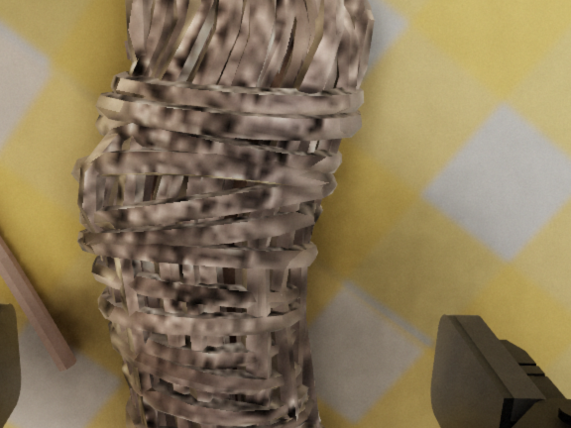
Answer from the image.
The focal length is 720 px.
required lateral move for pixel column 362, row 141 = right
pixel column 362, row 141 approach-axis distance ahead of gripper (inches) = 1.0
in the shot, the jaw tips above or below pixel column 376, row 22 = below
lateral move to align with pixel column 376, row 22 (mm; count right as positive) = 32
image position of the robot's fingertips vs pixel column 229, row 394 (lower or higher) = higher
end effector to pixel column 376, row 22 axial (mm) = 25
